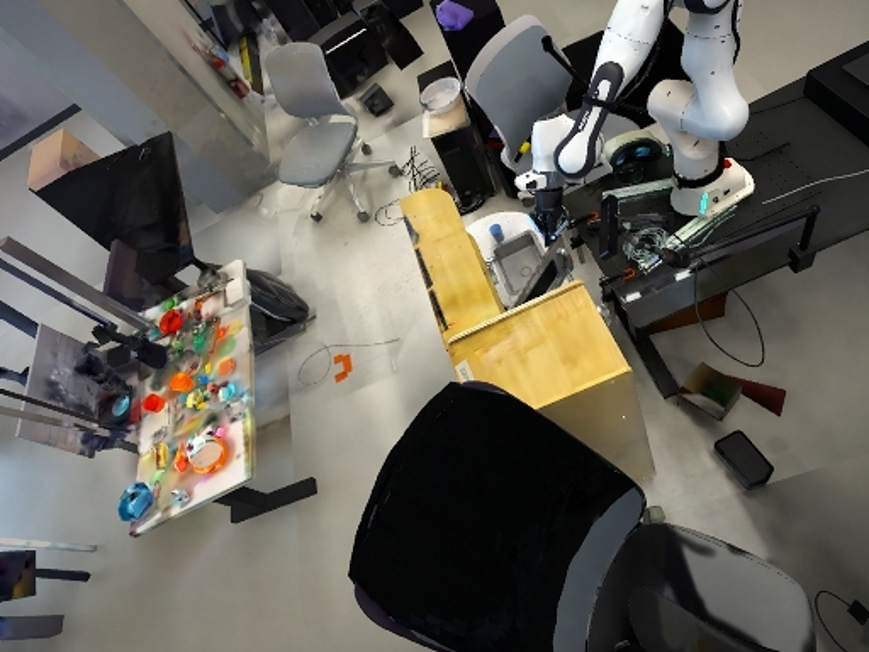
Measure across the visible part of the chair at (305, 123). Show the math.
True size ≈ 104.7 cm
Endpoints: (264, 61), (368, 218)
Size in pixels = √((368 − 264)² + (218 − 61)²) = 188 px
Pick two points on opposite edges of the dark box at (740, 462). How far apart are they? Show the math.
True size ≈ 12.1 cm
Endpoints: (730, 471), (757, 448)
Size in pixels = √((757 − 730)² + (471 − 448)²) = 35 px
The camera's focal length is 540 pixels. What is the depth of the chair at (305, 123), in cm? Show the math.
Depth = focal length × true size ÷ size in pixels = 540 × 104.7 ÷ 188 = 300.7 cm
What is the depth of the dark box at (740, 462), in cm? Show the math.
Depth = focal length × true size ÷ size in pixels = 540 × 12.1 ÷ 35 = 186.7 cm
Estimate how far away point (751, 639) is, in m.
1.256
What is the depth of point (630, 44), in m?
1.140
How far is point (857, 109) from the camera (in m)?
1.521
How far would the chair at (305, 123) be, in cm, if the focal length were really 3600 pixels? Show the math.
Depth = focal length × true size ÷ size in pixels = 3600 × 104.7 ÷ 188 = 2004.9 cm
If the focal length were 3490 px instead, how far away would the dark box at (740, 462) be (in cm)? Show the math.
Depth = focal length × true size ÷ size in pixels = 3490 × 12.1 ÷ 35 = 1206.5 cm
